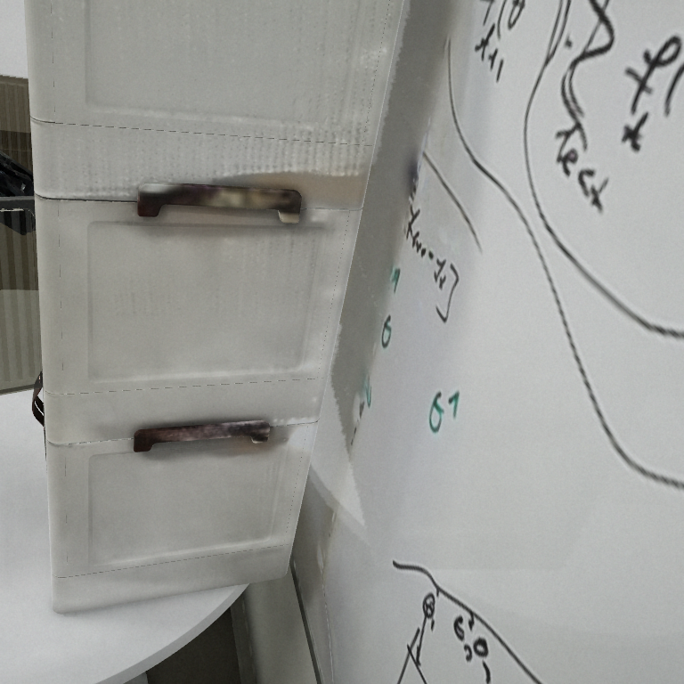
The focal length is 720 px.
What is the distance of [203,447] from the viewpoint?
31.74 inches

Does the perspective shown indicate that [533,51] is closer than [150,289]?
Yes

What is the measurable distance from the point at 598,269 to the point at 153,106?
37.0cm

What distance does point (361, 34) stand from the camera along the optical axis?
0.61 metres

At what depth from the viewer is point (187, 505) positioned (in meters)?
0.85

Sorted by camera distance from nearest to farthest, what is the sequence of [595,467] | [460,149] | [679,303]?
[679,303]
[595,467]
[460,149]

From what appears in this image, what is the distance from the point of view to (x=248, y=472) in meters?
0.85

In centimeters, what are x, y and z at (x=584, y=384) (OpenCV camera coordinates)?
(15.9, 2.8, 47.4)

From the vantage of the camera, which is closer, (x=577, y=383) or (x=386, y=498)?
(x=577, y=383)

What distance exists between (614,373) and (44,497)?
84.9cm

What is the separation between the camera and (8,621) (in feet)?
2.80

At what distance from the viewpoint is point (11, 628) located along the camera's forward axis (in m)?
0.85

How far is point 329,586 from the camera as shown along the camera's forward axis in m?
1.02

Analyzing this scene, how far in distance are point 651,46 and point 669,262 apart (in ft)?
0.42

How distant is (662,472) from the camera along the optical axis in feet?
1.33

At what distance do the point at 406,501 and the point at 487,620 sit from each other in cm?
18.4

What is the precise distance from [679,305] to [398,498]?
1.456ft

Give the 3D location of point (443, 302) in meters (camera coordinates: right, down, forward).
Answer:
(0.096, -0.037, 0.679)

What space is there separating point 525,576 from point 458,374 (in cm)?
18.6

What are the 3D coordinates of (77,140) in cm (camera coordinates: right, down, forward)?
(-21.2, -16.2, 57.9)

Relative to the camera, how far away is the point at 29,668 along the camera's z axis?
0.81 metres

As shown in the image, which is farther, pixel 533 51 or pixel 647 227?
pixel 533 51

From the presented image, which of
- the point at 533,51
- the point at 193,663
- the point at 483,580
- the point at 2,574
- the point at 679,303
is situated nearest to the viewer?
the point at 679,303
